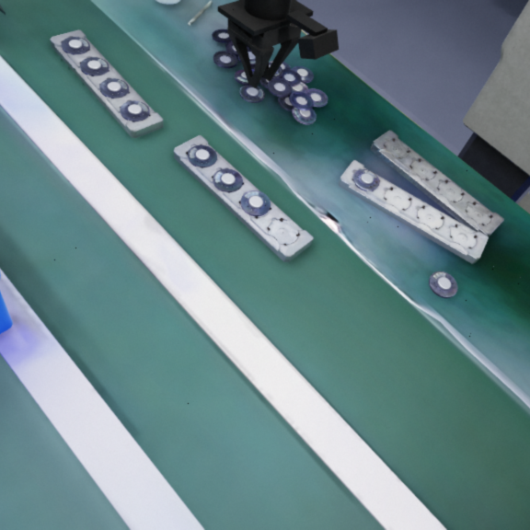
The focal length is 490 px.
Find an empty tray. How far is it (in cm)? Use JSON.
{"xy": [446, 199], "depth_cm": 68.7}
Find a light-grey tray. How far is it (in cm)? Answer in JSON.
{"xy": [279, 234], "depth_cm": 59.5}
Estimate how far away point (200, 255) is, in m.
0.568
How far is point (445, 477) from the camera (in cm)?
49.2
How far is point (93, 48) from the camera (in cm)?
70.1
